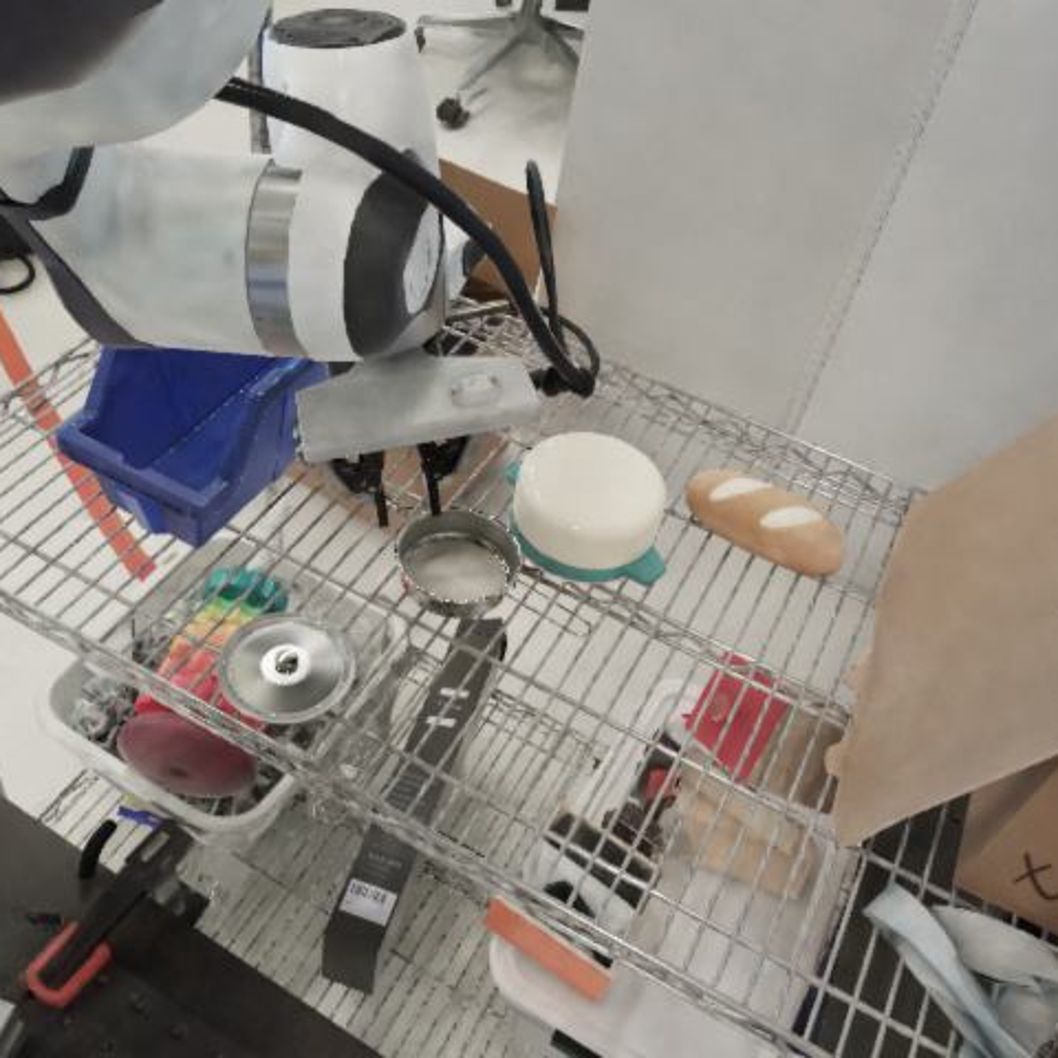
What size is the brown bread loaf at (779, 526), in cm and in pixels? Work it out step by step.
Physical size ≈ 13.7 cm
Endpoints: (687, 487), (843, 554)
Size in pixels = √((843 - 687)² + (554 - 487)²) = 170 px
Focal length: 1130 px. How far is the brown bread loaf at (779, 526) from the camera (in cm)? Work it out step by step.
Distance = focal length · physical size / size in pixels = 1130 · 13.7 / 170 = 91.1 cm
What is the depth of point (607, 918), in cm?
108.3
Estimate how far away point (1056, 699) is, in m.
0.65
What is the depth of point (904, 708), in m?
0.82
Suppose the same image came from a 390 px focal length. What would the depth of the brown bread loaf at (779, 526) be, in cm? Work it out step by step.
Distance = focal length · physical size / size in pixels = 390 · 13.7 / 170 = 31.4 cm
